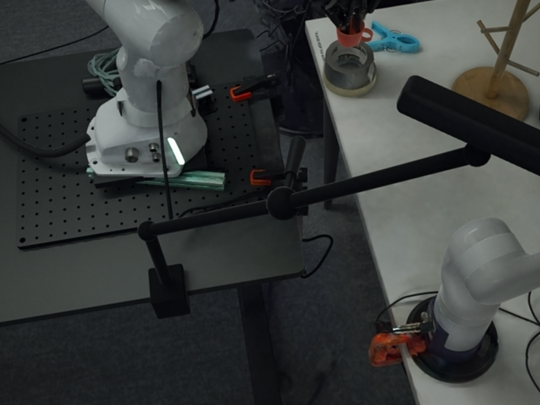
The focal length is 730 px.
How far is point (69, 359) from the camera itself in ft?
6.733

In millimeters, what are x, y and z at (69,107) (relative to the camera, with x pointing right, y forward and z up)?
(-406, 1476, 194)

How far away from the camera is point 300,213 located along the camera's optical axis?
55.91 inches

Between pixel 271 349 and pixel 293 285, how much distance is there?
0.256 m

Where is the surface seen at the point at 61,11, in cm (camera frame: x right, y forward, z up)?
(-79.3, 277.0, 72.7)

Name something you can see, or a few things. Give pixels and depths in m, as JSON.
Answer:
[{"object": "masking tape", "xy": [346, 93], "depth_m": 1.559}, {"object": "blue clip", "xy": [394, 40], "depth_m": 1.621}, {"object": "wooden mug tree", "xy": [475, 82], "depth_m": 1.562}, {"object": "grey duct tape roll", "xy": [360, 78], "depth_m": 1.529}]

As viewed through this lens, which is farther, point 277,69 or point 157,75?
point 277,69

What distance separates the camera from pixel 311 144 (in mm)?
2411

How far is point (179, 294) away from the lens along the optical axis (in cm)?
121.9

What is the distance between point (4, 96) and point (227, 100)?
1.526 ft

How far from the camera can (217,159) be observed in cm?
137.5

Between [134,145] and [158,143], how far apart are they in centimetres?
4.5

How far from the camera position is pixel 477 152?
0.722 meters

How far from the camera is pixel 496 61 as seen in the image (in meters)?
1.454

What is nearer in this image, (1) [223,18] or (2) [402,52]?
(2) [402,52]

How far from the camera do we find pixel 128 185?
4.434 ft

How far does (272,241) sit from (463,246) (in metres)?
0.391

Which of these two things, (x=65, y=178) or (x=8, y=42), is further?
(x=8, y=42)
